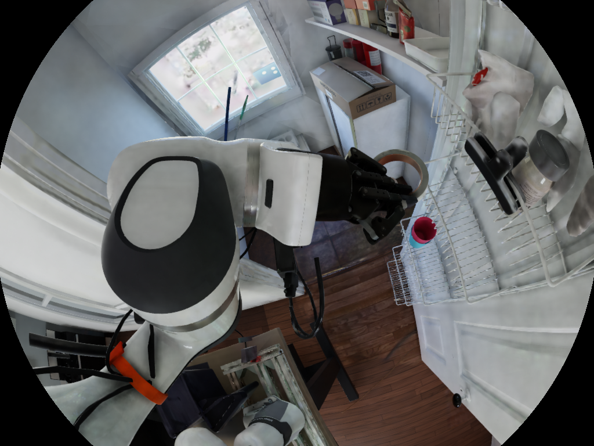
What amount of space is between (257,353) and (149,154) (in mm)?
680

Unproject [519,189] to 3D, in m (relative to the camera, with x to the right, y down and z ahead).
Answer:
(0.196, -0.030, 0.106)

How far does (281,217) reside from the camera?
140mm

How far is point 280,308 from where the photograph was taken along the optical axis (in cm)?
146.8

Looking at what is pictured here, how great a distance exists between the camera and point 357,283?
4.471 ft

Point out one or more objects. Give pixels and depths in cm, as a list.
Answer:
- cardboard box (333, 78): 91.5 cm
- red coffee bag (406, 28): 34.3 cm
- pink cup (422, 225): 58.6 cm

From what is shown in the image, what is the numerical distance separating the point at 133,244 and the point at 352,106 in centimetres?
99.8

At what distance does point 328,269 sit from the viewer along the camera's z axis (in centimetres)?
147.1

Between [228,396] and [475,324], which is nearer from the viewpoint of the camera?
[475,324]

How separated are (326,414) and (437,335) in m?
1.011

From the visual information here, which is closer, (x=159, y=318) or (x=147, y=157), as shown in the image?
(x=159, y=318)

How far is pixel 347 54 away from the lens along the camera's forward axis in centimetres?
104.4

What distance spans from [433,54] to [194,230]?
70.3 centimetres

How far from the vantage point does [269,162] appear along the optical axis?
15.0 cm

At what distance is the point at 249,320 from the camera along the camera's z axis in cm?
150.2

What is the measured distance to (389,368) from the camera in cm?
105.1

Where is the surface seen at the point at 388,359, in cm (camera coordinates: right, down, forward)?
(61.0, 90.2, 108.1)

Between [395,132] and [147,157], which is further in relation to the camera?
[395,132]
